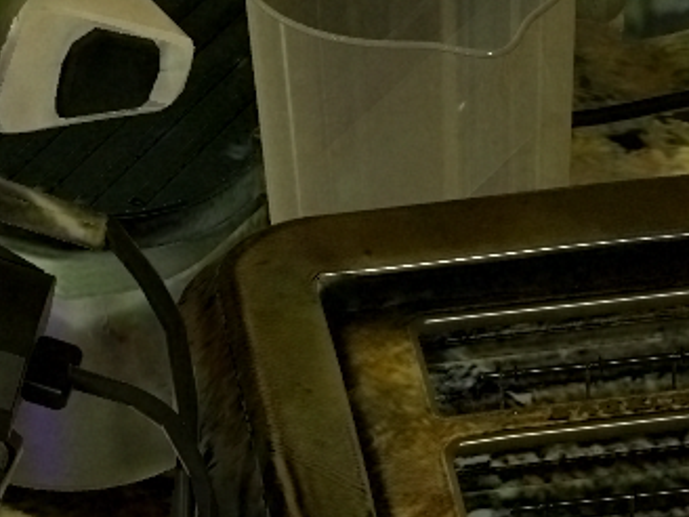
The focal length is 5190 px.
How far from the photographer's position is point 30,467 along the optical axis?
1.49 meters

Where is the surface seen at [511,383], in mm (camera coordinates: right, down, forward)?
(41, 31, 1280)

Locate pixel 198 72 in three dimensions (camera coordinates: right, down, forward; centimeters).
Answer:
(-4.4, -5.6, 155.6)

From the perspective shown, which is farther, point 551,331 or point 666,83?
point 666,83

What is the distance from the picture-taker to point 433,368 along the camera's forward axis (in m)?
1.27

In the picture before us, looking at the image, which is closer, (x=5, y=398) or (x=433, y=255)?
(x=5, y=398)

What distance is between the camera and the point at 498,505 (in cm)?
122.9

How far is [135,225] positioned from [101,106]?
239 mm

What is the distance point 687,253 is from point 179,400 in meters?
0.15

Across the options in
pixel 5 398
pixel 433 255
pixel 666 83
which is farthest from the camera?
pixel 666 83

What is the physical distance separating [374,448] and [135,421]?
282mm

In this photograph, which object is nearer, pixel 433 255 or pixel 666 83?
pixel 433 255

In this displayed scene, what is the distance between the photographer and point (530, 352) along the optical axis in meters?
1.27

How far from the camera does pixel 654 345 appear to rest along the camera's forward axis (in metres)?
1.28

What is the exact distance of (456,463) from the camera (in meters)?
1.22

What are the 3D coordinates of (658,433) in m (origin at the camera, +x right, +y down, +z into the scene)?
(0.074, 0.041, 1.225)

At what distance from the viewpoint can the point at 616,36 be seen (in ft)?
5.70

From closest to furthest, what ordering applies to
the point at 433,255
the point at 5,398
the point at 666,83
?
the point at 5,398, the point at 433,255, the point at 666,83

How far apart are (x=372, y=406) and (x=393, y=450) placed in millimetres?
19

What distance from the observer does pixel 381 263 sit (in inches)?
49.71

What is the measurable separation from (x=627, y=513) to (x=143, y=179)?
30.9cm

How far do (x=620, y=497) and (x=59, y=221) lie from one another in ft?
0.49

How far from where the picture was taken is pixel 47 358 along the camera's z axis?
3.814 feet
